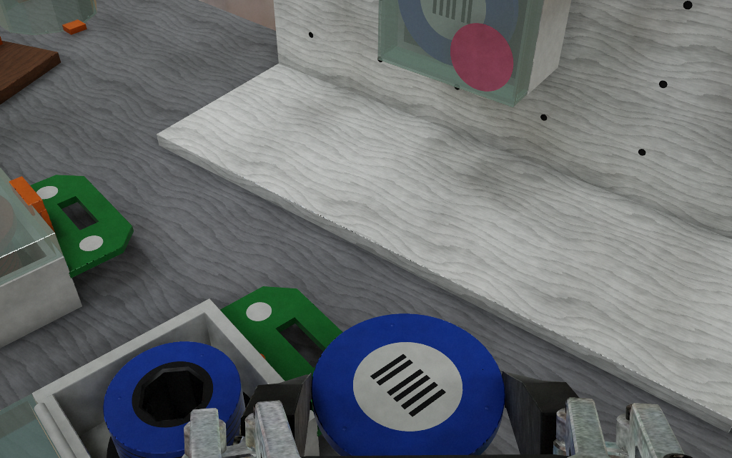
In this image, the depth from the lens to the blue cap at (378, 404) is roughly 22 cm.
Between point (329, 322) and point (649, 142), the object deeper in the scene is point (649, 142).
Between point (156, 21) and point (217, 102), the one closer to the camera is point (217, 102).
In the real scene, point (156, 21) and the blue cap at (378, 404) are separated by 46 cm, point to point.
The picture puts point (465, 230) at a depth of 38 cm.
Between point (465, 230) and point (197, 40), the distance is 29 cm.
